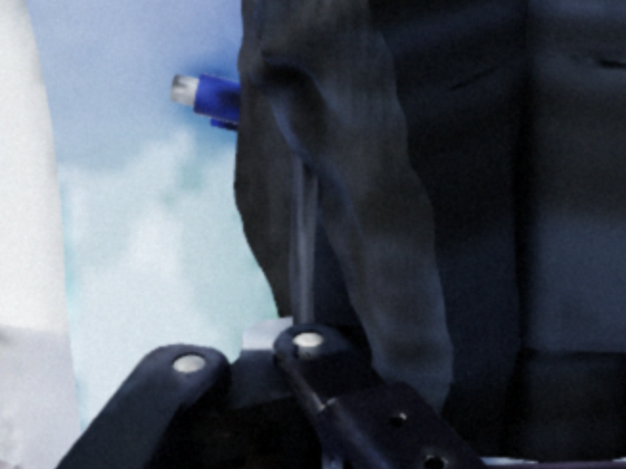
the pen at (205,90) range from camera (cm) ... 21.6
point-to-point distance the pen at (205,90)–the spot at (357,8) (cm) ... 13.0
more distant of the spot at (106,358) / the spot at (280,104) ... spot at (106,358)
